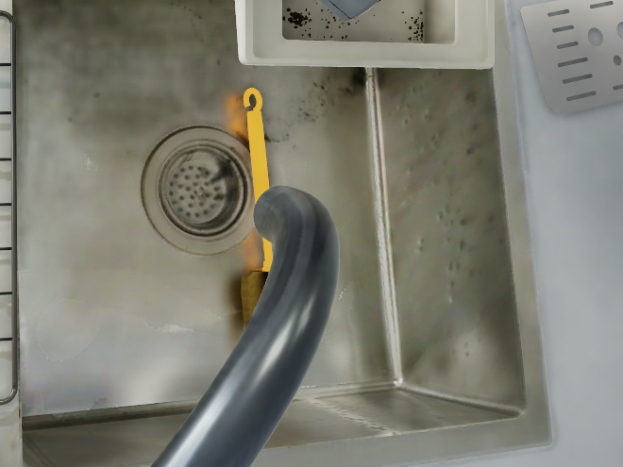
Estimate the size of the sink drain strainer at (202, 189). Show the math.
Real span ≈ 7.7 cm
Edges: (202, 145), (202, 233)
Apparent span = 233 − 145 = 88 px
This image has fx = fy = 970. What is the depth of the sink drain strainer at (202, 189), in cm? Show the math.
Depth = focal length × real span ÷ apparent span = 970 × 7.7 ÷ 88 = 84.9 cm
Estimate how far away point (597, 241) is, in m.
0.775
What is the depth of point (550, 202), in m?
0.766
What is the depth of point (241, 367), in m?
0.284
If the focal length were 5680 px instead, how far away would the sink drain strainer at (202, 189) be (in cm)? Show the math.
Depth = focal length × real span ÷ apparent span = 5680 × 7.7 ÷ 88 = 497.0 cm
